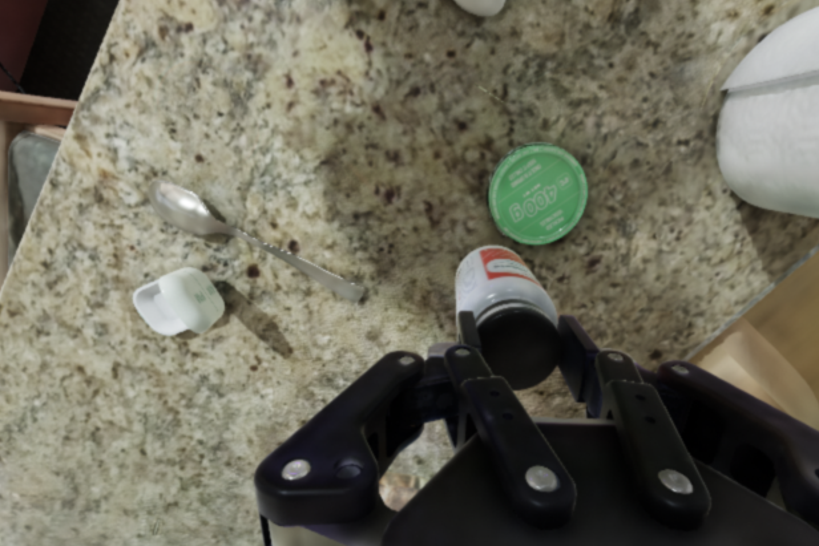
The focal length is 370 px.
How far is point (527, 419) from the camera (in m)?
0.084
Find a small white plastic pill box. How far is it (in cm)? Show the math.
Pixel: (193, 310)
Edge pixels: (164, 275), (192, 331)
Size in the image = √((192 − 164)² + (331 − 275)²) = 63 px
Physical size ≈ 4.1 cm
Depth = focal length × physical size / size in the image = 370 × 4.1 / 63 = 24.1 cm
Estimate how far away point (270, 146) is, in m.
0.267
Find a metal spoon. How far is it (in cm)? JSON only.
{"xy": [172, 209], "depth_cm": 26.7}
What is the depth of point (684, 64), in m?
0.251
